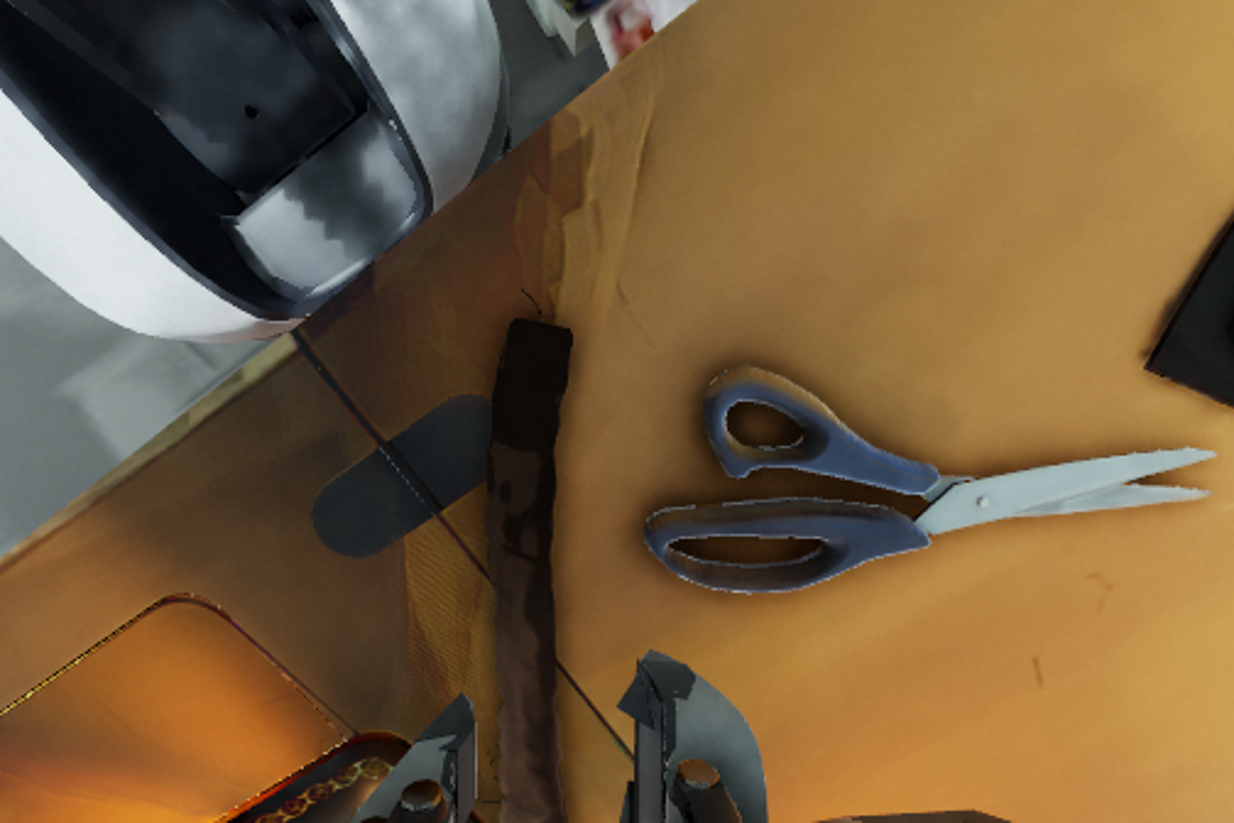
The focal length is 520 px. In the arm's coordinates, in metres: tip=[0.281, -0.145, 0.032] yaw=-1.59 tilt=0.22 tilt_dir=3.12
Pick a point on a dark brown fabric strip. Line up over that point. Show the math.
Dark brown fabric strip: at (530, 371)
Going straight down, the gripper lands at: (550, 632)
Error right in the image ≈ -0.006 m
Error up in the image ≈ 0.100 m
Image right, in the arm's axes = (cos(yaw), sin(yaw)) = (cos(-1.59), sin(-1.59)) = (-0.019, -1.000)
Image up, in the arm's axes = (-sin(yaw), cos(yaw)) = (1.000, -0.019)
Move = error right * image right + error up * image up = -0.006 * (-0.019, -1.000) + 0.100 * (1.000, -0.019) = (0.100, 0.004) m
Target = tip + move = (0.281, -0.145) + (0.100, 0.004) = (0.381, -0.141) m
Distance to move = sqrt(0.100^2 + 0.004^2) = 0.100 m
Lined up already (within 0.02 m)? 0.100 >= 0.02, so no
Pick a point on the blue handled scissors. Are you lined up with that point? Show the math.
Blue handled scissors: at (1041, 483)
Going straight down, the gripper lands at: (550, 632)
Error right in the image ≈ 0.171 m
Error up in the image ≈ 0.060 m
Image right, in the arm's axes = (cos(yaw), sin(yaw)) = (cos(-1.59), sin(-1.59)) = (-0.019, -1.000)
Image up, in the arm's axes = (-sin(yaw), cos(yaw)) = (1.000, -0.019)
Move = error right * image right + error up * image up = 0.171 * (-0.019, -1.000) + 0.060 * (1.000, -0.019) = (0.057, -0.172) m
Target = tip + move = (0.281, -0.145) + (0.057, -0.172) = (0.338, -0.317) m
Distance to move = sqrt(0.057^2 + (-0.172)^2) = 0.181 m
Lined up (within 0.02 m)? 0.181 >= 0.02, so no
